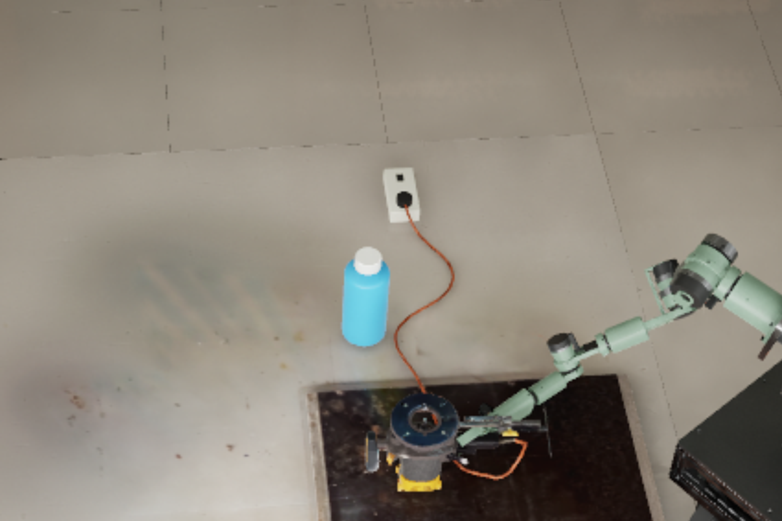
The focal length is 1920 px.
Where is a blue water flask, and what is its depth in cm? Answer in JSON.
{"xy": [365, 312], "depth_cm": 479.8}
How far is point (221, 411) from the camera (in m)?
4.71
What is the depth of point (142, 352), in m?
4.81
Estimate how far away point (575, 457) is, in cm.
472.1
